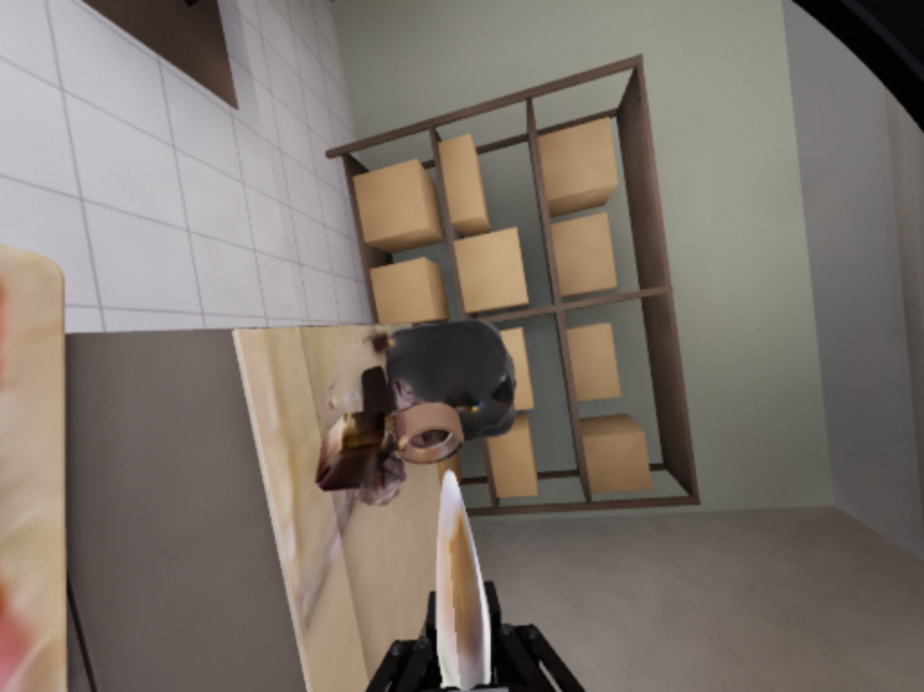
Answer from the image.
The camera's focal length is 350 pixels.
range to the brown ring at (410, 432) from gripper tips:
13.3 in.
